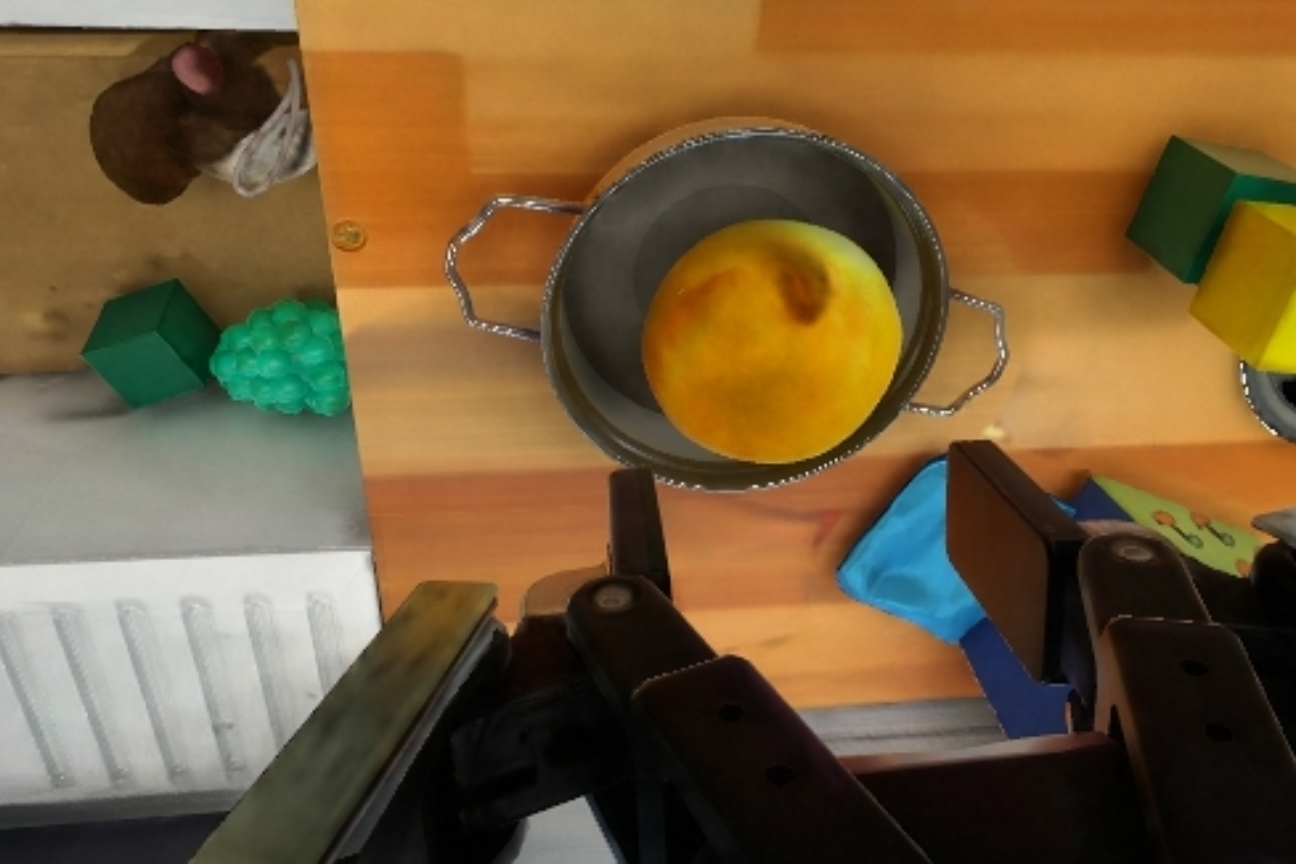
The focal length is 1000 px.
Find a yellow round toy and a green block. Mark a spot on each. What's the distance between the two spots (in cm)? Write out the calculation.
Yellow round toy: pixel (767, 353), depth ~ 21.3 cm
Green block: pixel (147, 340), depth ~ 33.8 cm
Difference across the image ~ 19.7 cm
Depth difference = 33.8 - 21.3 = 12.5 cm
Total distance = sqrt(difference across the image**2 + depth difference**2) = sqrt(19.7**2 + 12.5**2) = 23.3 cm
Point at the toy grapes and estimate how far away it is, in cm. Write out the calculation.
Position in the image: (311, 351)
Opposite edges: (278, 410), (283, 300)
Span in pixels = sqrt((283 - 278)**2 + (410 - 300)**2) = 110 px
True span ~ 3.9 cm
Depth = focal length * true span / span in pixels = 1000 * 3.9 / 110 = 35.5 cm
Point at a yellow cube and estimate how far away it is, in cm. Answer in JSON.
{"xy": [1260, 269], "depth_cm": 23.0}
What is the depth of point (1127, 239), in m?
0.28
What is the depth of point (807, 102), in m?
0.25
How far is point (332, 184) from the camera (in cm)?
24.5
